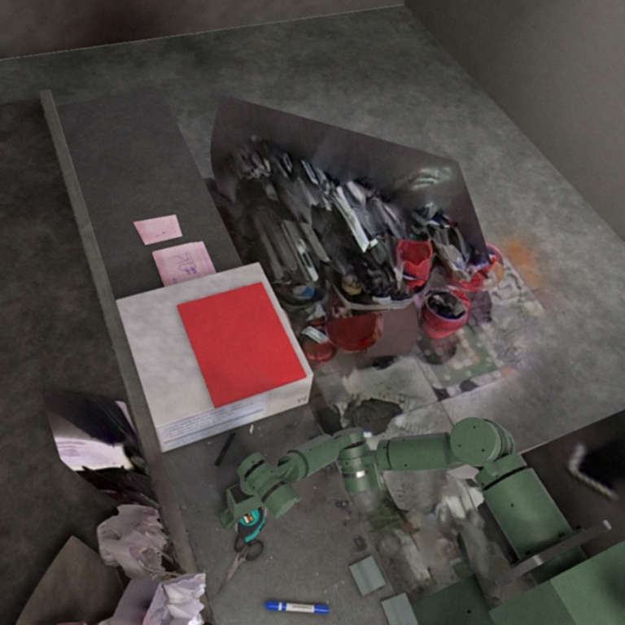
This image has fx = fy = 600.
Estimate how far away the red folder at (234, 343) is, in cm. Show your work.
Physical span ≈ 24.9 cm
Edges: (196, 358), (283, 325)
Span in the image = √((283 − 196)² + (358 − 325)²) = 93 px
Distance from the camera = focal length × physical span ÷ span in the image = 600 × 24.9 ÷ 93 = 160.6 cm
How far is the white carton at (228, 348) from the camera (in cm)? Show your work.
Physical span ≈ 41.8 cm
Edges: (138, 376), (291, 329)
Span in the image = √((291 − 138)² + (376 − 329)²) = 160 px
Distance from the camera = focal length × physical span ÷ span in the image = 600 × 41.8 ÷ 160 = 156.8 cm
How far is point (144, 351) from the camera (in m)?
1.56
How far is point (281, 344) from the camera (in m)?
1.60
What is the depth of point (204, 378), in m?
1.52
